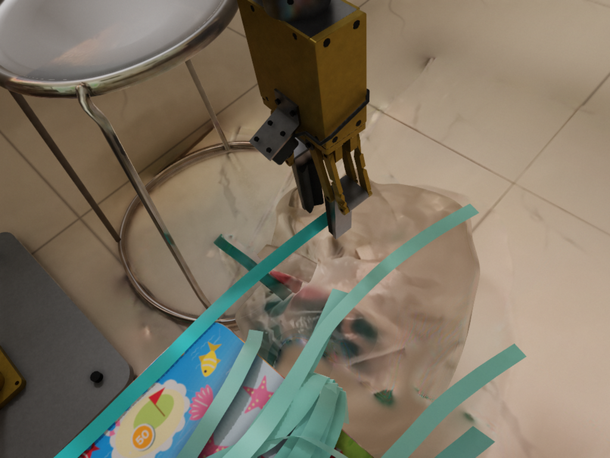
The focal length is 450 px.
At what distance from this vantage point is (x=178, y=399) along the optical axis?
15.77 inches

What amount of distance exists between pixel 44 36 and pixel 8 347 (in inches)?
21.19

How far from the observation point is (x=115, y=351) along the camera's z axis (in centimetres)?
71.7

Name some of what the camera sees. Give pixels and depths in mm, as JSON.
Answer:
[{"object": "teal strip", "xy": [173, 350], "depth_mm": 424}, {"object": "light blue strip", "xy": [397, 450], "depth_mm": 352}, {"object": "metal stool", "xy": [88, 59], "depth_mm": 421}]

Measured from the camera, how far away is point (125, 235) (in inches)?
34.19

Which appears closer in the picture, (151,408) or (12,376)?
(151,408)

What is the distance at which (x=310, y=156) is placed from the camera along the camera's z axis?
0.43 meters

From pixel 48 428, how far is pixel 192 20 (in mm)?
613

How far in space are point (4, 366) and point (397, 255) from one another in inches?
25.89

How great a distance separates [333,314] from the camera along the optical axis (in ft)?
1.37

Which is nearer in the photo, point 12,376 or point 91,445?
point 91,445

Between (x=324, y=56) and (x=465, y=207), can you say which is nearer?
(x=324, y=56)

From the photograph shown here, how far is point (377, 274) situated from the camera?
0.44 m

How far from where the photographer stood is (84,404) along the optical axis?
0.68m

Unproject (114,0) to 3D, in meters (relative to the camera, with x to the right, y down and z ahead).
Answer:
(-0.202, -0.241, 0.473)

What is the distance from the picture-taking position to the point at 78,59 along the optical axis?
42.3 cm

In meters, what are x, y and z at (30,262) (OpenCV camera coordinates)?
(-0.510, 0.062, 0.828)

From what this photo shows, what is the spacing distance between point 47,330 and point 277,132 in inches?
24.91
